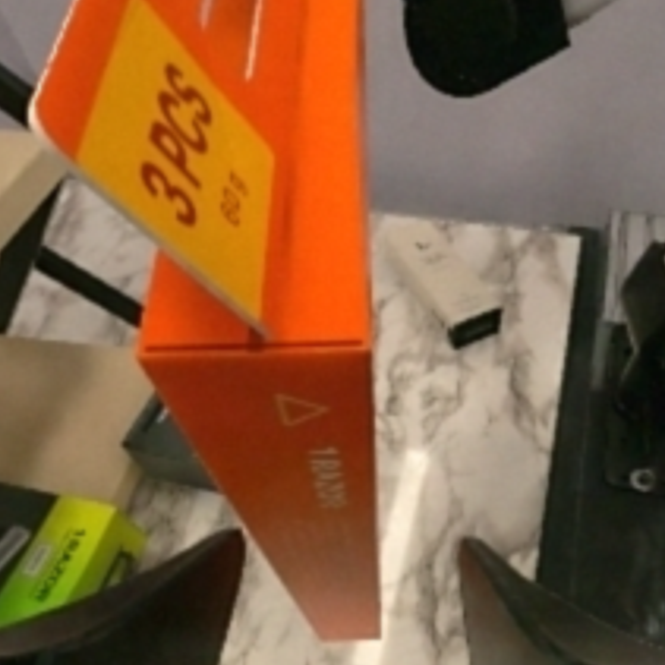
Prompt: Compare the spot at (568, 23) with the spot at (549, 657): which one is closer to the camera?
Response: The spot at (549, 657)

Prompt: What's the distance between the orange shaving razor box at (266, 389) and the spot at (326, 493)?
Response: 2.8 cm

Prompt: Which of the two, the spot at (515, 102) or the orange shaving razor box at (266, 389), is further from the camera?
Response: The spot at (515, 102)

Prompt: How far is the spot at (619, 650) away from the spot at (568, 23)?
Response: 27.1 cm

